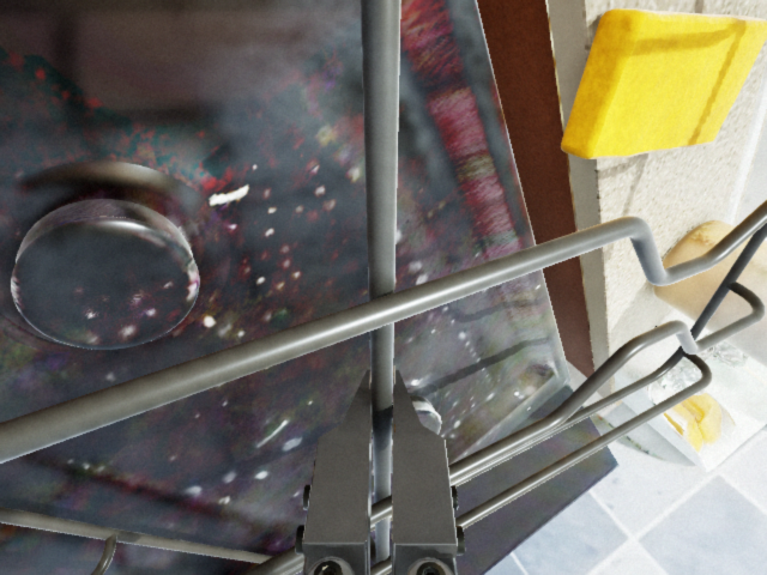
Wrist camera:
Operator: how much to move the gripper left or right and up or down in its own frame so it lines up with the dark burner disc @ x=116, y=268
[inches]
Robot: Left 3.9 in / up 0.7 in
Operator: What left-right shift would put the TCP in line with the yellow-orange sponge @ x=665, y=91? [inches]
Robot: Right 5.3 in
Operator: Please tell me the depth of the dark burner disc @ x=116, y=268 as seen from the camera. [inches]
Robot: Roughly 6.4 in
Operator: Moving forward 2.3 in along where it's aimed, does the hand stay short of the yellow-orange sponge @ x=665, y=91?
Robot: Yes
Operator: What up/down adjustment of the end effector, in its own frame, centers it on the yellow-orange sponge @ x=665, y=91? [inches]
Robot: Up 2.6 in
